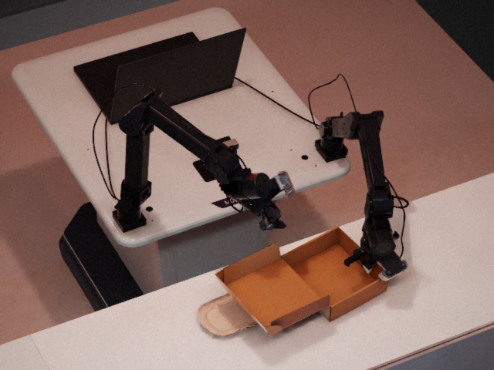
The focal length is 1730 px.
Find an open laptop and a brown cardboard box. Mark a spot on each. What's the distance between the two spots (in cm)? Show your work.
Open laptop: at (213, 68), depth ~ 477.6 cm
Brown cardboard box: at (326, 278), depth ~ 436.9 cm
Offset across the image ~ 63.0 cm
Depth offset = 477.6 - 436.9 = 40.7 cm
Total distance = sqrt(offset across the image**2 + depth offset**2) = sqrt(63.0**2 + 40.7**2) = 75.0 cm
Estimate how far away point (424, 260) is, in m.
4.442
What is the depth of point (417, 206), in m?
4.585
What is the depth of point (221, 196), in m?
4.585
